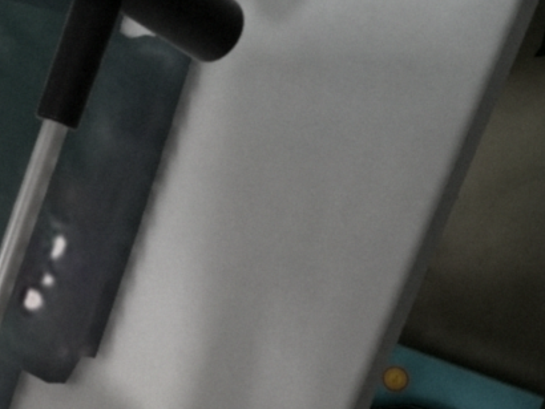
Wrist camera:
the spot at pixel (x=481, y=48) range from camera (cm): 23.9
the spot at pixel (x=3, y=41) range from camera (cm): 27.7
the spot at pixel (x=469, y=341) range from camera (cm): 95.4
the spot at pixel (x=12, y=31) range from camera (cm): 27.7
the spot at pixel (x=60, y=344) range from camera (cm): 25.7
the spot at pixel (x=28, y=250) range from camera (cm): 26.4
